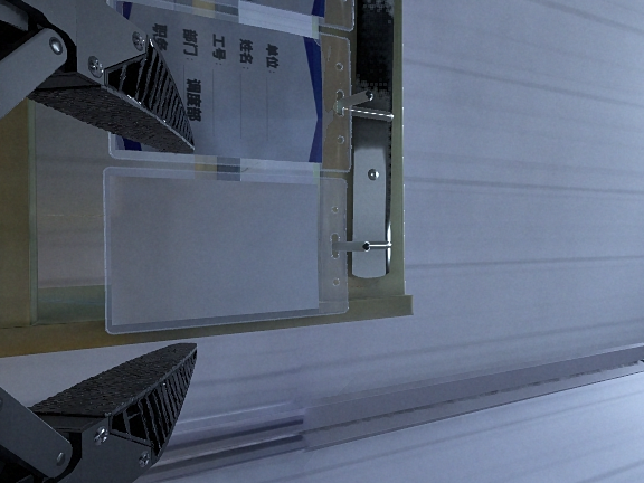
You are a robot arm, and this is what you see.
A string stretched from pixel 238,101 to the id card at 282,229 would measure 2.6in.
Looking through the camera, pixel 124,267 is about 7.6in away.
Seen from the camera, the id card at 282,229 lies at a depth of 8.6in.
The vector from pixel 106,62 to pixel 372,8 has a length of 7.1in.
In this image, the depth of pixel 221,112 is roughly 8.0in.
The image puts pixel 271,60 at a depth of 8.4in.
